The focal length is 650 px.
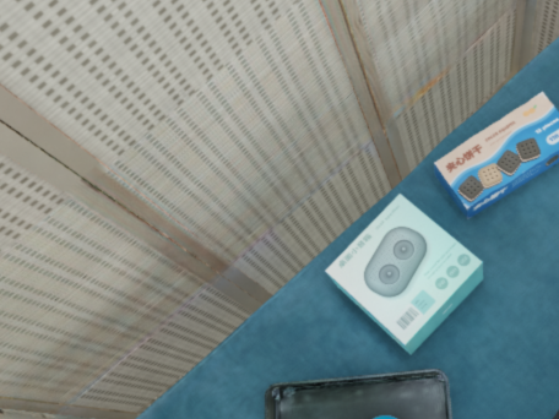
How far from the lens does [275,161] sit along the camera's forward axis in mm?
1309

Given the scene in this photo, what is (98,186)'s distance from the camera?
3.406 ft

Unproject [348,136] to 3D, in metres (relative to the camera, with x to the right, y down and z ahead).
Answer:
(0.154, -0.160, 1.423)

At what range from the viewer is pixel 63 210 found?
1.044 metres

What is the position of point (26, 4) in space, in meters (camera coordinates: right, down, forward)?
(-0.282, -0.230, 0.771)

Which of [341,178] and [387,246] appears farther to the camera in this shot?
[341,178]

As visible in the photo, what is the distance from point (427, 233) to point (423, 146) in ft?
2.734

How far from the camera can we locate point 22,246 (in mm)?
1052

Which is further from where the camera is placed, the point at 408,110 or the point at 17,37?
the point at 408,110

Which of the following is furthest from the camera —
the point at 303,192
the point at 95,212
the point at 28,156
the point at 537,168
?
the point at 303,192

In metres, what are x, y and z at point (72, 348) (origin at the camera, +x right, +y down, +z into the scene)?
(-0.418, 0.285, 1.356)

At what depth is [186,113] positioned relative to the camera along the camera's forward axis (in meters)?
1.055

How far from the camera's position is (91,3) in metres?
0.818

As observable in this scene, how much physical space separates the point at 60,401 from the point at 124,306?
1.075 feet

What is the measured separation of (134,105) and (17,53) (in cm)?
19.7

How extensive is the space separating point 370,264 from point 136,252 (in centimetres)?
49.7

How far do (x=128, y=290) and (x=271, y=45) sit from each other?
573 millimetres

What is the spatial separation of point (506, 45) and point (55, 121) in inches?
48.53

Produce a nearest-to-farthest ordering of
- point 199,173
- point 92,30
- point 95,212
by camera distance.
point 92,30 → point 95,212 → point 199,173

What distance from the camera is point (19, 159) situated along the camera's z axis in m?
0.910

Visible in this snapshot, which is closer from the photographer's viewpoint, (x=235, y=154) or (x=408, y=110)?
(x=235, y=154)

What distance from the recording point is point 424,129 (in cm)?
166.0

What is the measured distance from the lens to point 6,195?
95.6cm
